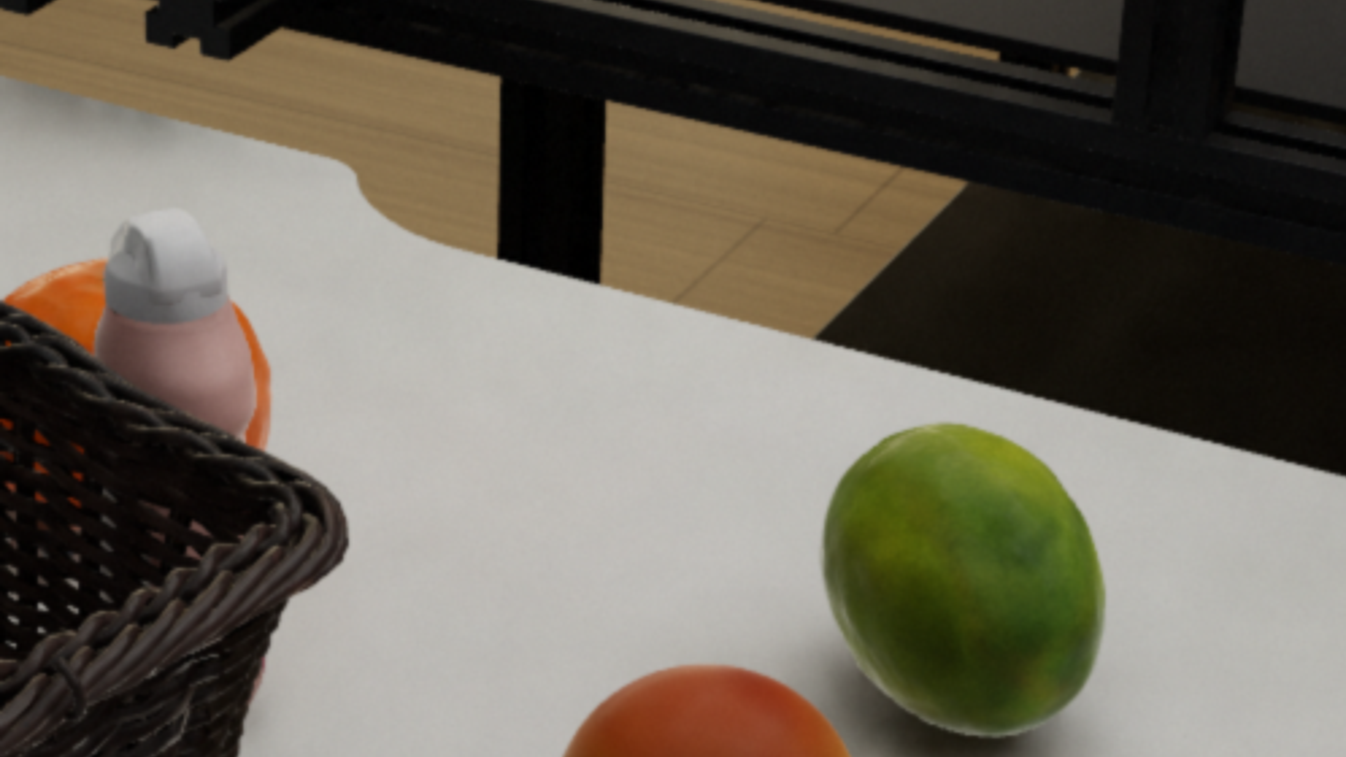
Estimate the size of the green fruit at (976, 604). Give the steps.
Actual span ≈ 7.6 cm
Edge pixels: (892, 435), (1037, 725)
Apparent span = √((1037 - 892)² + (725 - 435)²) = 324 px
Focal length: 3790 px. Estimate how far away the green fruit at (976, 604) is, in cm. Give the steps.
Distance = focal length · actual span / apparent span = 3790 · 7.6 / 324 = 88.9 cm
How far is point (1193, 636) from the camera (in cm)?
93.9
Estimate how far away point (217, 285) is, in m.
0.835
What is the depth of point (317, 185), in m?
1.140
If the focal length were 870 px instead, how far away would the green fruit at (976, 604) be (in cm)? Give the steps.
Distance = focal length · actual span / apparent span = 870 · 7.6 / 324 = 20.4 cm
